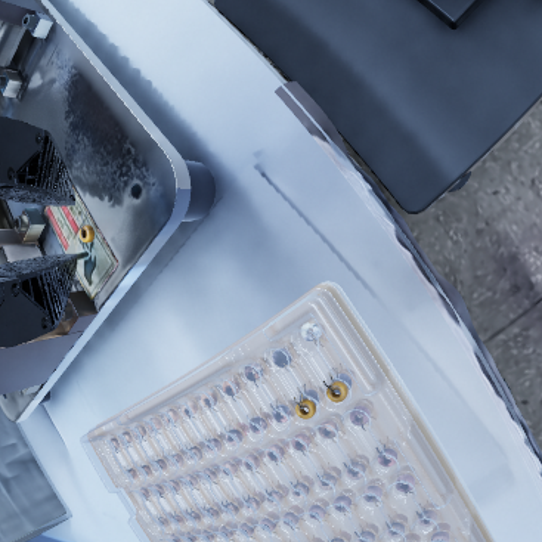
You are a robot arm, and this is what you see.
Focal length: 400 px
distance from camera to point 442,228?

0.819 m

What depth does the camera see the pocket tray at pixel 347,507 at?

0.178 m

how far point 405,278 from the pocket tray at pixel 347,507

0.117 m

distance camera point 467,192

0.783 m

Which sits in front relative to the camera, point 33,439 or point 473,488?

Point 473,488

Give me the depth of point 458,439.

0.172 m

